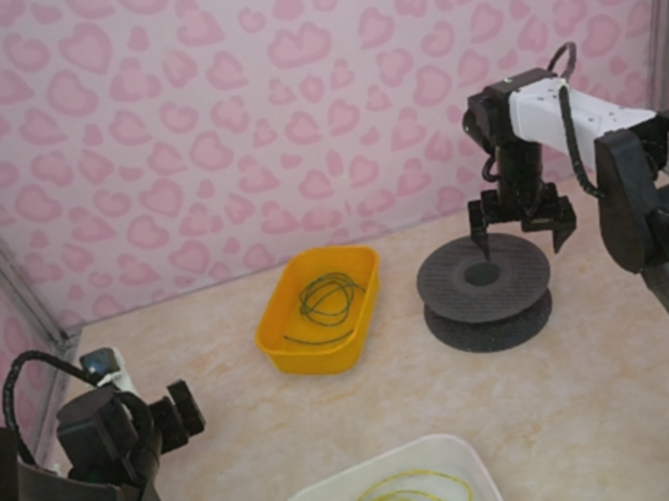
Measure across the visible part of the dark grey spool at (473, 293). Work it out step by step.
Physical size ≈ 18.2 cm
Edge pixels: (421, 298), (548, 288)
Size in pixels = sqrt((548 - 421)^2 + (298 - 288)^2) = 127 px
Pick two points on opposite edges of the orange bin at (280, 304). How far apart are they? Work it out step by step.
Physical size ≈ 16.7 cm
Edge pixels: (272, 294), (370, 322)
Size in pixels = sqrt((370 - 272)^2 + (322 - 294)^2) = 102 px
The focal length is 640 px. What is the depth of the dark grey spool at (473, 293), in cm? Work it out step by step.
Distance = focal length * physical size / size in pixels = 640 * 18.2 / 127 = 91.7 cm
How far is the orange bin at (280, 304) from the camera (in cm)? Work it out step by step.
Distance = focal length * physical size / size in pixels = 640 * 16.7 / 102 = 104.8 cm
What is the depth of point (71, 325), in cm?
122.6
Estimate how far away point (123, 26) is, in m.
0.945
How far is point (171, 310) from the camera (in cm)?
116.7
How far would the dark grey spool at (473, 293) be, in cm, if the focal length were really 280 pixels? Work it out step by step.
Distance = focal length * physical size / size in pixels = 280 * 18.2 / 127 = 40.1 cm
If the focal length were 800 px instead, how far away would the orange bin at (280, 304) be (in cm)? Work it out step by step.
Distance = focal length * physical size / size in pixels = 800 * 16.7 / 102 = 131.0 cm
